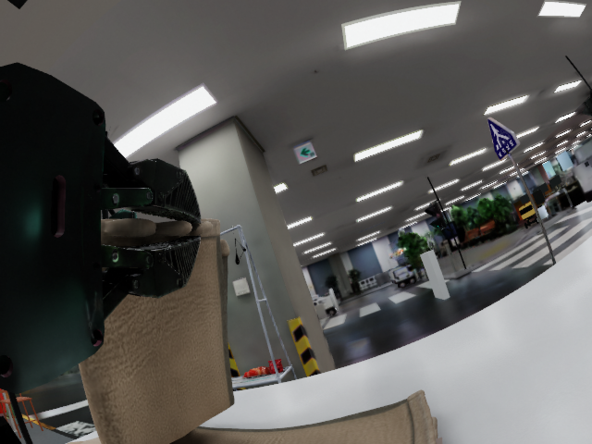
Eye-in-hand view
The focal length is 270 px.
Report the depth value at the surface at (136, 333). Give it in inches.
It's 6.4 in away.

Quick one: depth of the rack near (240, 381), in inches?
Approximately 66.3 in.

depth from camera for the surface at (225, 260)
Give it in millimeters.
It's 273 mm away.

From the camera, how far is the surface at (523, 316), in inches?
Maybe 9.8 in.

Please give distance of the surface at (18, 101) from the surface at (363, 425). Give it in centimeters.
I get 28.2 cm.

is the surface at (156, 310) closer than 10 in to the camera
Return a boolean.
true

